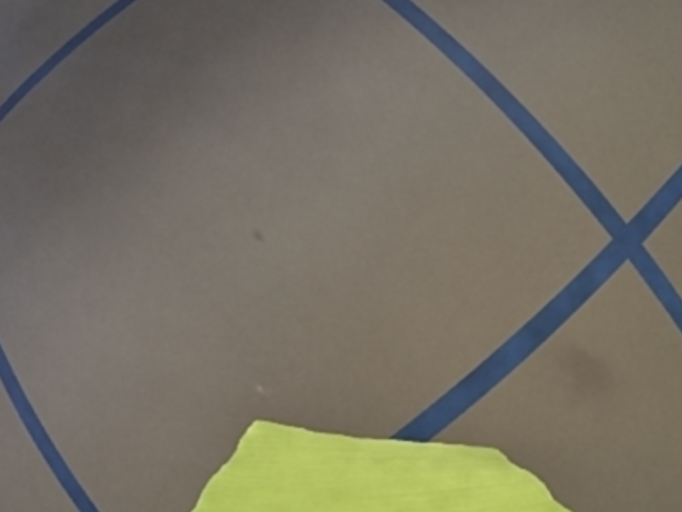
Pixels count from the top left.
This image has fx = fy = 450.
Tell me how far it is between the point at [659, 398] and the point at [365, 80]. [millimetres] Leave out the unit.
=> 170
dist the point at [613, 73] to the point at [81, 263]? [millimetres] Leave out the unit.
=> 241
I'm trying to tell which is farther from the camera, the point at [659, 398] or the point at [613, 73].
=> point at [613, 73]
Quick one: depth of the point at [61, 327]? [millimetres] Leave out the unit.
=> 161
Can you tell how far the point at [81, 263] is from the camera? [millimetres] Leave out the unit.
=> 165
I'd like the distance from the camera to the point at [322, 192]. [millimetres] Leave out the unit.
=> 161
Checking: how far is the point at [365, 80] from my camera right now? [millimetres] Leave out the unit.
=> 170
Quick one: depth of the point at [94, 412]? [millimetres] Leave out the unit.
=> 153
